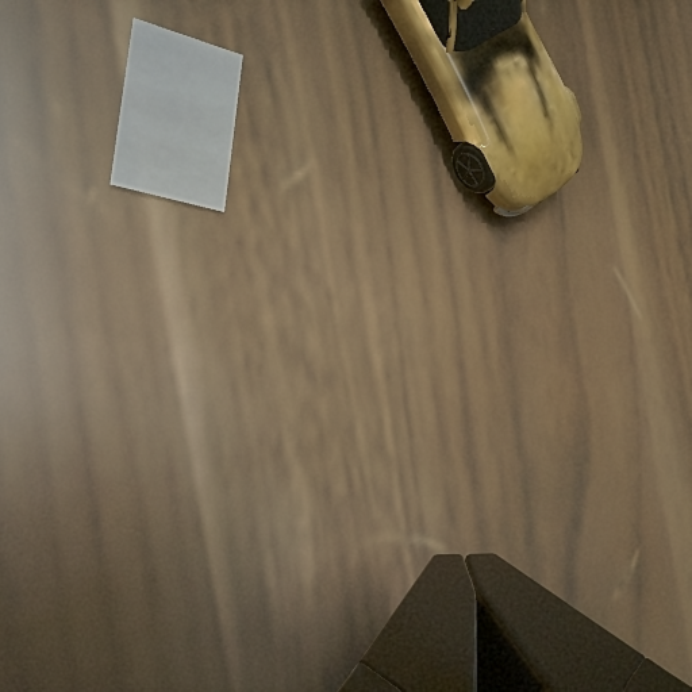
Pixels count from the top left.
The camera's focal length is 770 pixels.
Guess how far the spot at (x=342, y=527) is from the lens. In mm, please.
137 mm.
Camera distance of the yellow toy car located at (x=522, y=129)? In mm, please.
148 mm.
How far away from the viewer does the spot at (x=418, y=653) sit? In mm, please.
73 mm.
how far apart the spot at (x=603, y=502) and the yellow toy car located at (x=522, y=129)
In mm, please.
81 mm.
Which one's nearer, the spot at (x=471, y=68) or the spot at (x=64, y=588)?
The spot at (x=64, y=588).
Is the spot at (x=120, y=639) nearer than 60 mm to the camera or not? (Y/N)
N.
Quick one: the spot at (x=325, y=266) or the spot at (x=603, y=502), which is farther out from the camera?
The spot at (x=603, y=502).
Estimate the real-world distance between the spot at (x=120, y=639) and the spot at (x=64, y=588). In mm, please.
12 mm.
